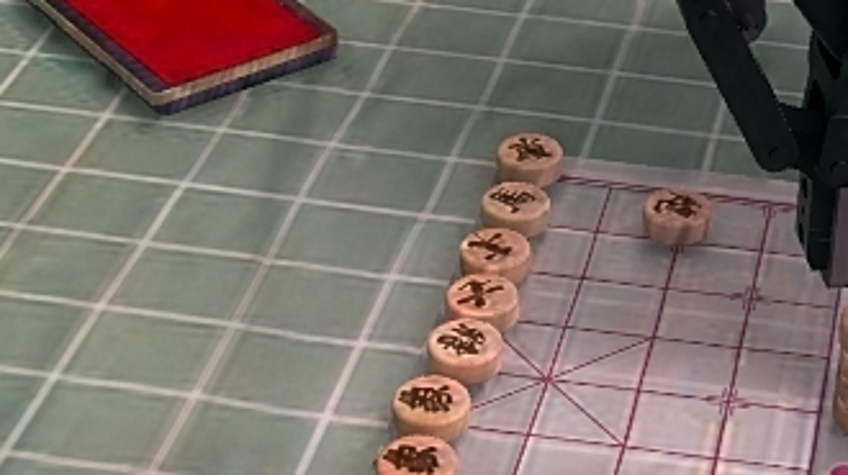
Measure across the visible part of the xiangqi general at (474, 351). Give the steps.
Real span ≈ 2.5 cm
Opposite edges: (427, 351), (503, 351)
Span in pixels = 503 - 427 = 76 px
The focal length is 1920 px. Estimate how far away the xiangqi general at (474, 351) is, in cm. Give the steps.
Depth = focal length * real span / span in pixels = 1920 * 2.5 / 76 = 63.2 cm
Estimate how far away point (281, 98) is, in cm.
77.5
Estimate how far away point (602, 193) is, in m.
0.726
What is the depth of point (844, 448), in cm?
61.6
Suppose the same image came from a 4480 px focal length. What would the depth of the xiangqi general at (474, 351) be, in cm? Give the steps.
Depth = focal length * real span / span in pixels = 4480 * 2.5 / 76 = 147.4 cm
